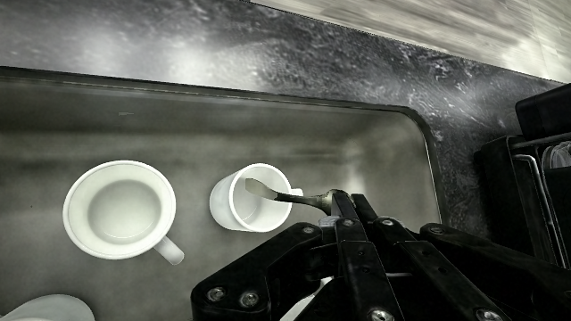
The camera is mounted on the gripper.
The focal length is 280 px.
Input: how far away is the white mug at pixel [121, 201] from the spot at pixel [196, 23]
A. 4 inches B. 8 inches
Output: B
Input: Depth reading at the white mug at pixel [121, 201]?
A. 39 inches B. 17 inches C. 12 inches D. 26 inches
Output: C
Input: Roughly how far is the spot at pixel [259, 193] from the spot at pixel [550, 293] in the actual scene?
A. 33 inches B. 65 inches C. 8 inches D. 16 inches
Output: C
Input: Give the depth of the spot at pixel [368, 193] relative to the camera.
A. 35 inches B. 17 inches C. 8 inches
Output: B
Input: Is the spot at pixel [14, 39] nearer the camera than the spot at pixel [96, 242] is?
A. No B. Yes
Output: B
Input: how far the spot at pixel [208, 108] from the spot at pixel [14, 39]
A. 1 inch B. 2 inches C. 11 inches D. 5 inches
Output: D
Input: Based on this photo, what's the distance between the spot at pixel [368, 193] and the spot at pixel [96, 242]?
A. 14 inches B. 58 inches C. 121 inches D. 28 inches
Output: A
